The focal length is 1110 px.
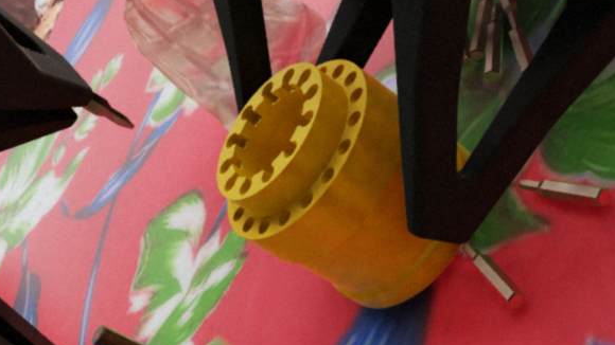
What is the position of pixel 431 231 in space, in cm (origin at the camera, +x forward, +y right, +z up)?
(23.6, 2.6, -1.3)

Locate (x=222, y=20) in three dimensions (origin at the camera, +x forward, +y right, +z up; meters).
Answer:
(0.306, -0.024, 0.042)

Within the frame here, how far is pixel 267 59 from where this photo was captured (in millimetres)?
306

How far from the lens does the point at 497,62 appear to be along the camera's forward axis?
293 mm

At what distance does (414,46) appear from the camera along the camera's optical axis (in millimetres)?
221

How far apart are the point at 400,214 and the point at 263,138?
0.043 meters

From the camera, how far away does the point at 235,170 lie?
10.65 inches

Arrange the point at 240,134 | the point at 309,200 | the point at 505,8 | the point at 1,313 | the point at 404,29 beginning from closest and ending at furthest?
the point at 1,313, the point at 404,29, the point at 309,200, the point at 240,134, the point at 505,8

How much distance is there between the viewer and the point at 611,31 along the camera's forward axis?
23.3 cm

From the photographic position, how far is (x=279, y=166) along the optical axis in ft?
0.831

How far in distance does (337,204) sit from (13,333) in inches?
5.37

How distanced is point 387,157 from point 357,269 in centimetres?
3.0

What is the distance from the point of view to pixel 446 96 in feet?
0.743

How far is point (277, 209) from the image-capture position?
259 millimetres

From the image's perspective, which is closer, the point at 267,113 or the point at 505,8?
the point at 267,113

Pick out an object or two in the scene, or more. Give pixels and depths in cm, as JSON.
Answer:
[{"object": "yellow tiered screwdriver bit holder", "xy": [297, 135], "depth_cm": 25.4}, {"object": "small metal rod", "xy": [495, 12], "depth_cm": 30.5}]

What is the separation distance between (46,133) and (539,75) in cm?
10.5

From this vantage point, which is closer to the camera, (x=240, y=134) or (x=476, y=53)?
(x=240, y=134)
